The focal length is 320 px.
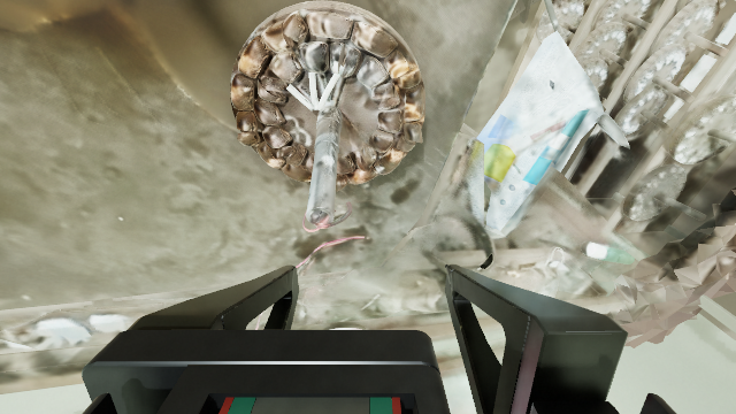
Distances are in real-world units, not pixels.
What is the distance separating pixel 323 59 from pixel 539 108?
2.419ft

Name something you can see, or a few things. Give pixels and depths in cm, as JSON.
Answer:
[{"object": "stator", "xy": [360, 108], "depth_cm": 23.7}]

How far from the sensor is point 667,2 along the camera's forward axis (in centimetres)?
63.2

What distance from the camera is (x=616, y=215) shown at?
718mm

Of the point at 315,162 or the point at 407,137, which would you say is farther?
the point at 407,137

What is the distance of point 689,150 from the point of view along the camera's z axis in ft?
2.01

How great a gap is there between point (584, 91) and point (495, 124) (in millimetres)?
223

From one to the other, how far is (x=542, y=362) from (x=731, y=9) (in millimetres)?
1089

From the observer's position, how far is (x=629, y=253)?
2.309 ft

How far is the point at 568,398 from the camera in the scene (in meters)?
0.08

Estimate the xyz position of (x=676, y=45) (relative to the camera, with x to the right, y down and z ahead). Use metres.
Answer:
(0.627, -0.328, 0.654)

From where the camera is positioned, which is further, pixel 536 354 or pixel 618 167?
pixel 618 167

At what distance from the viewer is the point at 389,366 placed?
59 mm

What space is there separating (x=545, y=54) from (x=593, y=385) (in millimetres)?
871

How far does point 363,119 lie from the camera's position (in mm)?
244

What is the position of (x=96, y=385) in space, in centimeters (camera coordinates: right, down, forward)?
(-5.2, 3.4, 6.1)

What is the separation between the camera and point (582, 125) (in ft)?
2.18

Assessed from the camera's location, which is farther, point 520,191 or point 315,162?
point 520,191
